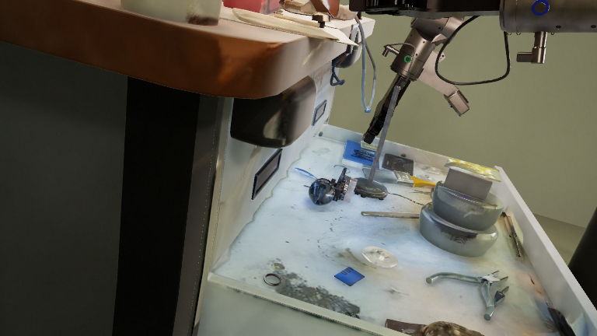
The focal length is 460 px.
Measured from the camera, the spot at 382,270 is 60.3 centimetres away.
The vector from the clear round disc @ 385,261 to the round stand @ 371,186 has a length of 24.2 centimetres.
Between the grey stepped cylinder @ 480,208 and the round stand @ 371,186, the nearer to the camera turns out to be the grey stepped cylinder.
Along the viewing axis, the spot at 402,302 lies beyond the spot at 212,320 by 9.6 centimetres.
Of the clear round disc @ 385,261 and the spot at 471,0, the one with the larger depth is the clear round disc @ 385,261.
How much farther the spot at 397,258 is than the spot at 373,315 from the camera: 12.8 centimetres.
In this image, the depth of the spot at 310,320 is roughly 42.6 centimetres.
